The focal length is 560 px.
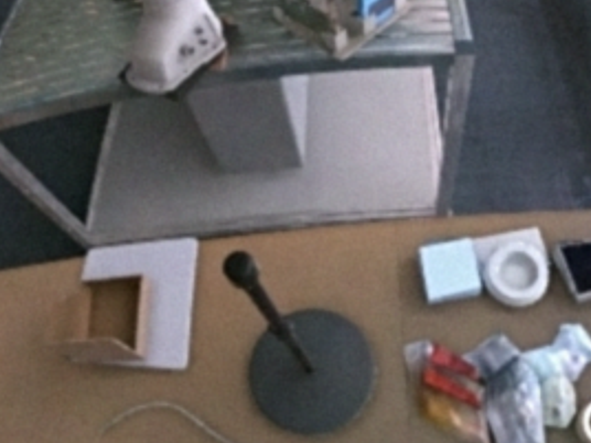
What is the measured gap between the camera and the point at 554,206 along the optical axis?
1.739 m

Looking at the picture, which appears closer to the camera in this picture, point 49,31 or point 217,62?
point 217,62

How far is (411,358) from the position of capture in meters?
0.840

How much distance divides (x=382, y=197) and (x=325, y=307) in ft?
2.729

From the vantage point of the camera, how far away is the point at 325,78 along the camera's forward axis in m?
1.957

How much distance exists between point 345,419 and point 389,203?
959mm

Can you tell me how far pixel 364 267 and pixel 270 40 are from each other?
1.729 ft

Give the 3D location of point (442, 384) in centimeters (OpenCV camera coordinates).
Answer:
(22.2, 24.8, 79.9)

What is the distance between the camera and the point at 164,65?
1.032 metres

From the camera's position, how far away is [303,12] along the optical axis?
3.486 ft

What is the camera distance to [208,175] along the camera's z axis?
6.044ft

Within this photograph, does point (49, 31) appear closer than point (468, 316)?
No

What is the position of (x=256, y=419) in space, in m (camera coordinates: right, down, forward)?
(-0.068, 0.311, 0.846)

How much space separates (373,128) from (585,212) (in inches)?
38.67

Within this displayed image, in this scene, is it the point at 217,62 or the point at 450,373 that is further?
the point at 217,62

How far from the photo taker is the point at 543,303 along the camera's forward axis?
849mm

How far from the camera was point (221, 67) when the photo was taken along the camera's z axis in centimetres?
110.6
